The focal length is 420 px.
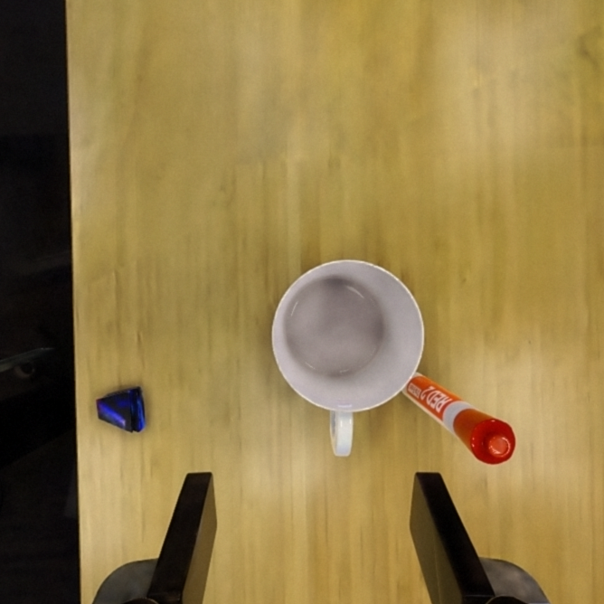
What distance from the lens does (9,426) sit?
577 millimetres

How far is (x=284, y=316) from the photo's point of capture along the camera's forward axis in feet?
0.86

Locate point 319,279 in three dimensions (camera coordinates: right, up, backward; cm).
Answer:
(1.1, 1.3, -26.6)

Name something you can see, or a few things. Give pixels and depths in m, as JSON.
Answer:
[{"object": "white cup", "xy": [340, 363], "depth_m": 0.270}, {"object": "black blue wedge", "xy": [130, 407], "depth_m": 0.269}]

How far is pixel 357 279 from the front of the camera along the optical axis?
261 millimetres

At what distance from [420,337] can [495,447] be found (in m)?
0.06

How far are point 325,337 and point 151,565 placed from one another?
7.34 inches

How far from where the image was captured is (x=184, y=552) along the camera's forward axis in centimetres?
9.3

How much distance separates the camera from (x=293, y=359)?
262 mm

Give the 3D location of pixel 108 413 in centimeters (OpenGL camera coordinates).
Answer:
(-12.5, -7.3, -26.8)

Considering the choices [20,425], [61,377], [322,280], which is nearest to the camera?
[322,280]

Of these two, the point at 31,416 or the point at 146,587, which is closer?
the point at 146,587

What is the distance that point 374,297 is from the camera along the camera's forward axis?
0.871 ft

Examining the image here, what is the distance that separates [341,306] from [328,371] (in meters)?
0.04

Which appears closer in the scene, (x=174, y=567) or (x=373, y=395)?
(x=174, y=567)

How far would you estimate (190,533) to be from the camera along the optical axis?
98mm

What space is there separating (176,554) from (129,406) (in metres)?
0.20

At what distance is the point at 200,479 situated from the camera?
115 mm
